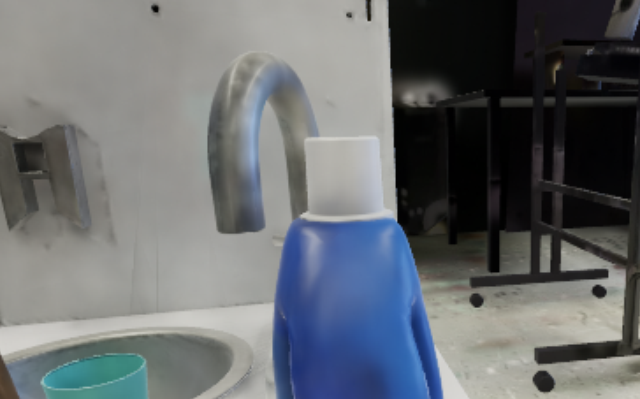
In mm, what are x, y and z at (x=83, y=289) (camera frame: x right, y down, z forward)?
(-166, 69, 458)

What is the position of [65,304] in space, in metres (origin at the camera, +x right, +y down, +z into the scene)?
(-0.179, 0.081, 0.459)

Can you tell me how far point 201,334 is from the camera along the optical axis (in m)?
0.389

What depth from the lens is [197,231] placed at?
1.495ft

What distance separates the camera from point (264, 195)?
0.454 metres

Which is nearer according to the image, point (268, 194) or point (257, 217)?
point (257, 217)

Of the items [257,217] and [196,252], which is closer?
[257,217]

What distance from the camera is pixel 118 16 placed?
1.441 ft

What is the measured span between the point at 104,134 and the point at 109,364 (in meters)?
0.167

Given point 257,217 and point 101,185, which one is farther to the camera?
point 101,185

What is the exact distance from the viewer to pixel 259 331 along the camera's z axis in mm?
396

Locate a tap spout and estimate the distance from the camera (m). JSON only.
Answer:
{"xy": [247, 83], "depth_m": 0.253}

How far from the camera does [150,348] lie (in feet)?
1.319

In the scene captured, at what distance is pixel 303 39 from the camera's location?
443 millimetres

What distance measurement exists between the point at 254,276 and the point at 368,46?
0.639 feet

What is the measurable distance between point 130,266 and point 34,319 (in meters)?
0.076

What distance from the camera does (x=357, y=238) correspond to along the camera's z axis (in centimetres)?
14.5

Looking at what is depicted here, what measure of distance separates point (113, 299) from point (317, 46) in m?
0.239
